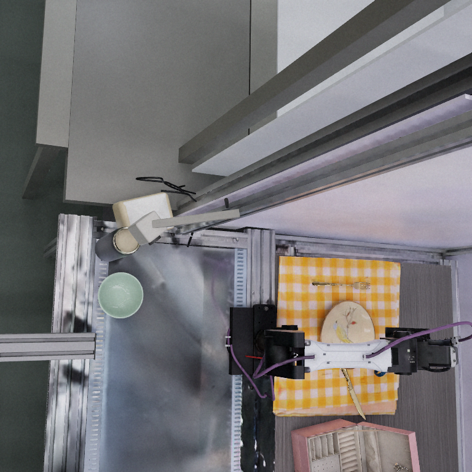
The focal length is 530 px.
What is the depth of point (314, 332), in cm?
154.5
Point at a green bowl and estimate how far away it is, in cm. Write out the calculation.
Location: (112, 301)
Opposite edges: (97, 295), (143, 295)
Apparent size = 143 - 97 = 46 px
Actual size ≈ 10.7 cm
Distance from the camera = focal length · actual size / apparent size = 530 · 10.7 / 46 = 123.3 cm
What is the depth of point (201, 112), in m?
1.459
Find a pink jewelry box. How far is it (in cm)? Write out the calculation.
Location: (378, 441)
Opposite edges: (292, 445), (416, 445)
Apparent size = 416 - 292 = 124 px
Actual size ≈ 32.9 cm
Distance from the camera = focal length · actual size / apparent size = 530 · 32.9 / 124 = 140.6 cm
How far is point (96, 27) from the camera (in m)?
1.353
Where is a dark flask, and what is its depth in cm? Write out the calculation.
Location: (110, 252)
Opposite edges: (109, 233), (122, 257)
Apparent size = √((122 - 109)² + (257 - 233)²) = 27 px
Actual size ≈ 6.3 cm
Distance from the camera = focal length · actual size / apparent size = 530 · 6.3 / 27 = 123.7 cm
